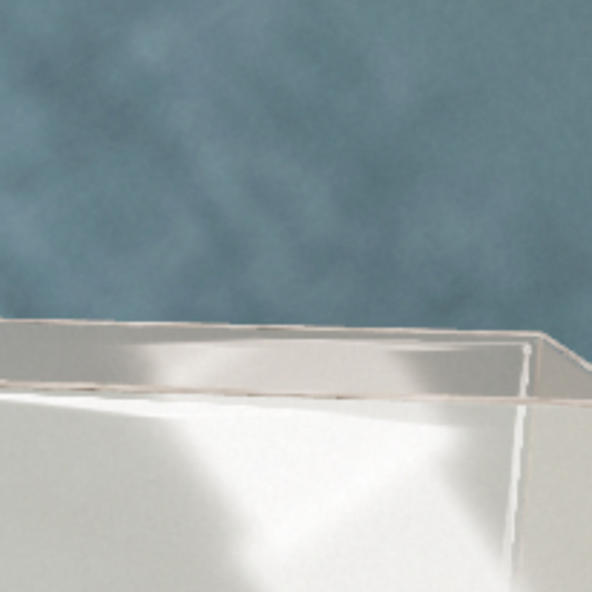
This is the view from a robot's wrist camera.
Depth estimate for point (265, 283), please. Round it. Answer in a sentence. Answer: I'd estimate 28 cm.
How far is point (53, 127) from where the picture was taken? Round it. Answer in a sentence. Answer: I'd estimate 27 cm.
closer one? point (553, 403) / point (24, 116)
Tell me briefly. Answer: Closer: point (553, 403)
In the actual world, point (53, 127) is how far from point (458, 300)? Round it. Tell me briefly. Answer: Around 10 cm.
